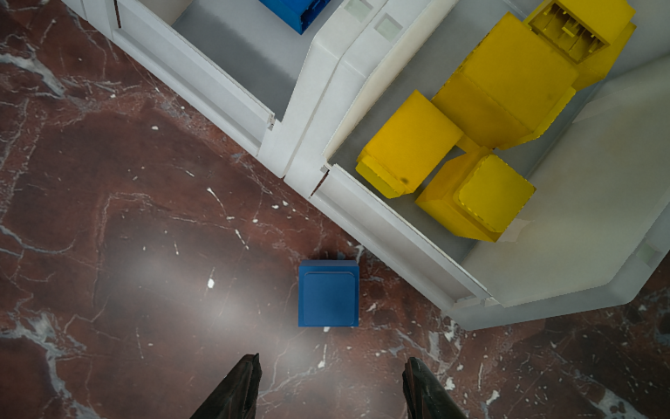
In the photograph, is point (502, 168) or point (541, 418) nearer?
point (502, 168)

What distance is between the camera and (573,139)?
5.96 inches

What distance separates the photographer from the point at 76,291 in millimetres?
156

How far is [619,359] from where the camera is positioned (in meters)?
0.167

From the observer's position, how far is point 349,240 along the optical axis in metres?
0.162

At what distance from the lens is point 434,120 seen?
0.129 m

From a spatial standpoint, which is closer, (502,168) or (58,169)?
(502,168)

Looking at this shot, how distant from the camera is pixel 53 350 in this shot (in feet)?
0.509

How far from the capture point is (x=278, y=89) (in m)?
0.158

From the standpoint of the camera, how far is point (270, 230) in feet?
0.527

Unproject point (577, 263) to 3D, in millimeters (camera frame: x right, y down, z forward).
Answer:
(89, 20, 99)

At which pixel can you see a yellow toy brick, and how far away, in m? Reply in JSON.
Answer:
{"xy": [397, 174], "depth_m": 0.128}

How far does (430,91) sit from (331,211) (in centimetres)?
9.9

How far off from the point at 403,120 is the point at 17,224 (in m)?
0.224

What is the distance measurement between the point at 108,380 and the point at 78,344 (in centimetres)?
2.7

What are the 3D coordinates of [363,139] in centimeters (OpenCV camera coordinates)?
(1.7, -4.2, 16.0)

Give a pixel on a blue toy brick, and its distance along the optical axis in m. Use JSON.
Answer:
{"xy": [325, 305], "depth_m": 0.137}

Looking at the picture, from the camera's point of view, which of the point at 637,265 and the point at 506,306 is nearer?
the point at 637,265

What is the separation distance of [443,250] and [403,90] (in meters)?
0.099
